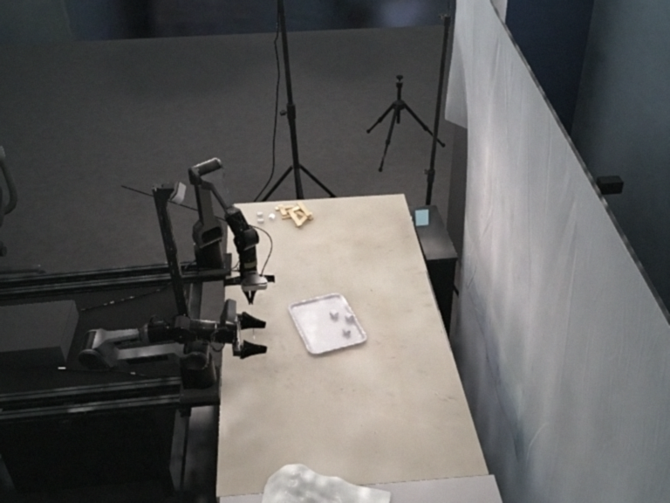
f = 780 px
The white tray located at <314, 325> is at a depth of 2.50 m.
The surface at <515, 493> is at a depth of 2.18 m.
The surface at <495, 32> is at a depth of 2.09 m.
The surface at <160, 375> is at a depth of 2.34 m.
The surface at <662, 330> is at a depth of 1.11 m.
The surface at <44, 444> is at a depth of 2.48 m.
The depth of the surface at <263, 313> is 2.56 m.
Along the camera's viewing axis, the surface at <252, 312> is 2.57 m out.
